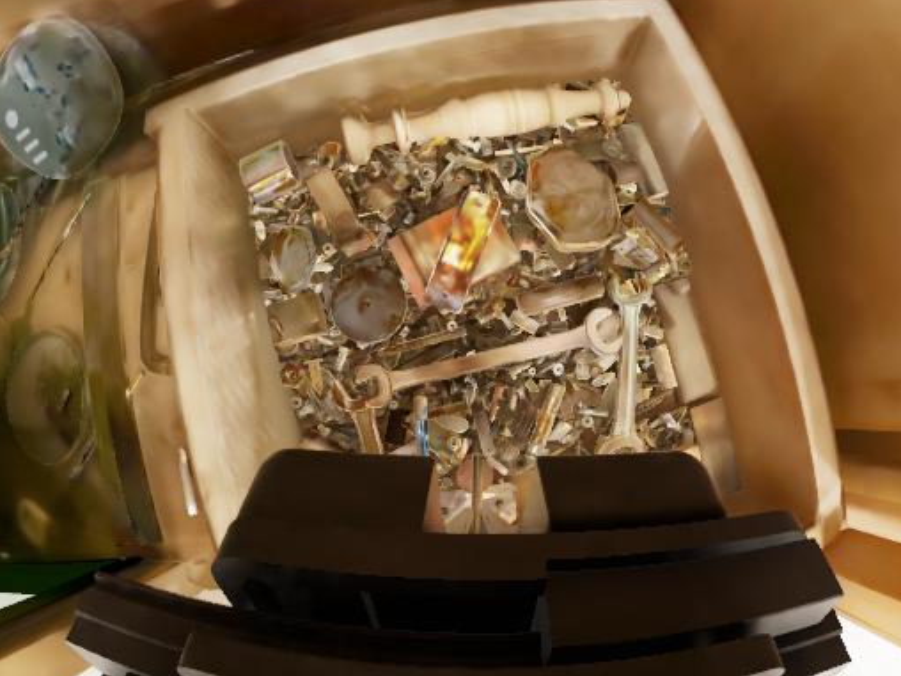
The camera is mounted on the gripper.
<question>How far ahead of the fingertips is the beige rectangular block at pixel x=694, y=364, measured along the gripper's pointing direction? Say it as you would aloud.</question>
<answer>One hundred thirty-one millimetres.</answer>
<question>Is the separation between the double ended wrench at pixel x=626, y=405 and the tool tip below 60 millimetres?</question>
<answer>No.</answer>
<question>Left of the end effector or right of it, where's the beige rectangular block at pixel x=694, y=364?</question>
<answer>Right.</answer>
